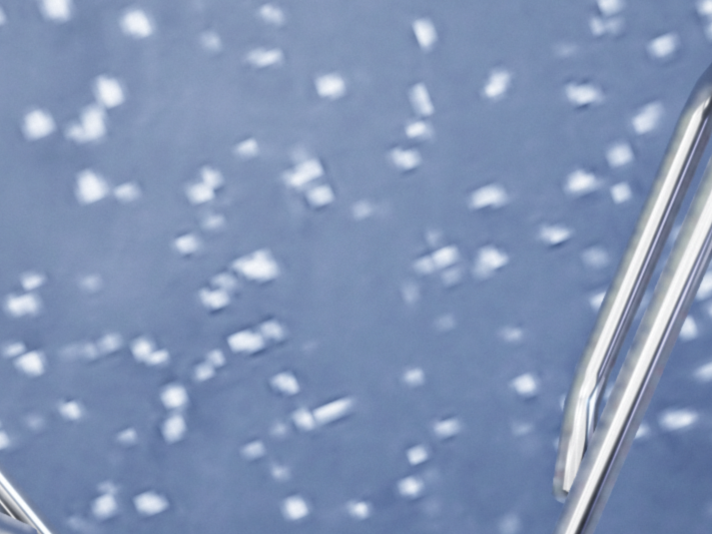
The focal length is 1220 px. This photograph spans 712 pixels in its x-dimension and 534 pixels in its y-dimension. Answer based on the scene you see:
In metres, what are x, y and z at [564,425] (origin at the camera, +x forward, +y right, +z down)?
(0.132, 0.022, 0.017)

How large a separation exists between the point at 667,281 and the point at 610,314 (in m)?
0.014

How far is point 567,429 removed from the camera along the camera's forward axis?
131 mm

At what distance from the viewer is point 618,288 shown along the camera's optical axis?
132 millimetres

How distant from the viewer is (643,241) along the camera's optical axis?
5.13 inches

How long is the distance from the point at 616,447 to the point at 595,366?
0.014 m

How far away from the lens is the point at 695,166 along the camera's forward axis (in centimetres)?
12.9

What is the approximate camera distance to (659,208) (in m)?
0.130

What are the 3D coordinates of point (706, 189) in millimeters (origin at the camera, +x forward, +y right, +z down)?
(117, 33, -7)

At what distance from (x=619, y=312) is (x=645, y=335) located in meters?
0.012

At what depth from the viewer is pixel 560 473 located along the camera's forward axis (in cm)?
12.8

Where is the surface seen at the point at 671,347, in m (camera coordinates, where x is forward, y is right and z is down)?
(0.120, 0.030, 0.008)

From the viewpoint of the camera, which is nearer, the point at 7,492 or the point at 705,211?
the point at 705,211

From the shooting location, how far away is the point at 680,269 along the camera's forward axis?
0.118 meters

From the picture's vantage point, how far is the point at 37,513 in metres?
0.138

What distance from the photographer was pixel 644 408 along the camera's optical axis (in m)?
0.121
